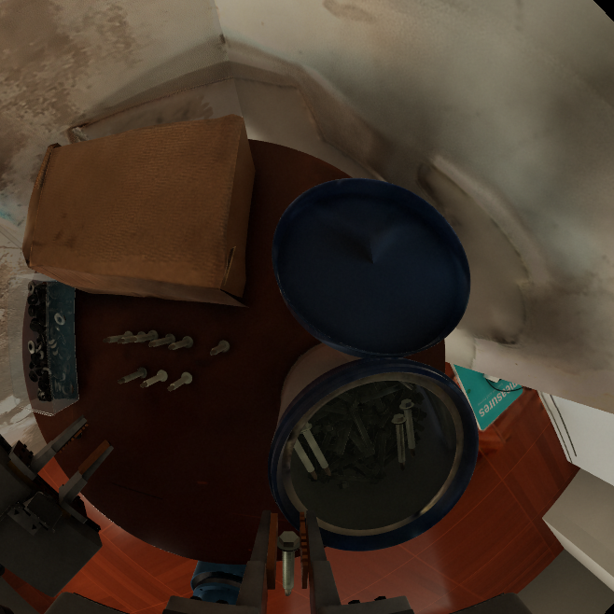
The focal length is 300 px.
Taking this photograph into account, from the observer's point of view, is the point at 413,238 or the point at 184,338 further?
the point at 184,338

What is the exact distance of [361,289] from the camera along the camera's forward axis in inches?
7.71

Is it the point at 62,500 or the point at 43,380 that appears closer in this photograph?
the point at 62,500

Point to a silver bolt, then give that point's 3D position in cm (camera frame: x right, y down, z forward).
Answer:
[288,542], at (-0.7, 10.8, 10.8)

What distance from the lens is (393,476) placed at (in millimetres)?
232

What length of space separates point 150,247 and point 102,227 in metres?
0.05

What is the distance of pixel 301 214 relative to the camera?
217 mm

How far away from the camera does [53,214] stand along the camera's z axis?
0.639ft

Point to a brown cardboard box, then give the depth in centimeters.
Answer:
(202, 177), 20.2 centimeters

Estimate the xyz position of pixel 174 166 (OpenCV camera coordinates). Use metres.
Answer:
(-0.102, -0.111, 0.201)

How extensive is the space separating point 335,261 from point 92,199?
0.21 meters

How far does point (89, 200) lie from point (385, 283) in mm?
249

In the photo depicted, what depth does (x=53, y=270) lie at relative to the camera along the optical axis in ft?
0.67

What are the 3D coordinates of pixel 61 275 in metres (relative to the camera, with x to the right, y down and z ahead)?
(-0.234, -0.031, 0.218)

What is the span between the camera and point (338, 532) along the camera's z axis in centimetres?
16.3

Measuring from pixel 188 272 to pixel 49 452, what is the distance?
7.23 inches

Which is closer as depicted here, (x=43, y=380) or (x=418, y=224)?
(x=418, y=224)

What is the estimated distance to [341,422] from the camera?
0.23 meters

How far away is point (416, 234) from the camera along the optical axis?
0.712ft
